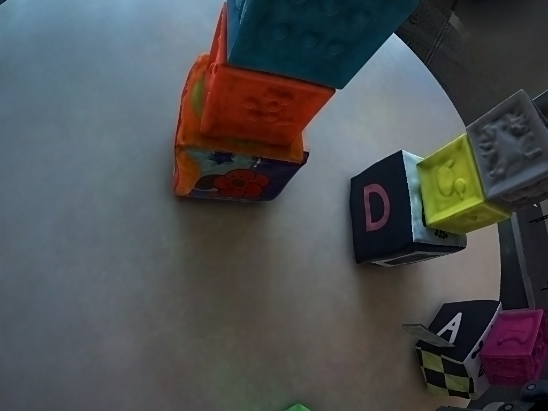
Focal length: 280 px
Q1. what's the real distance the grey block at (519, 146) to the orange block at (240, 99)
A1. Roughly 0.163 m in a straight line.

Q2. Of the two, the grey block at (519, 146) and the pink block at (509, 347), which is closest to the camera?
A2. Looks like the grey block.

Q3. Please tell me whether pixel (282, 20) or the orange block at (240, 99) is farther from the camera.
A3. The orange block at (240, 99), by depth.

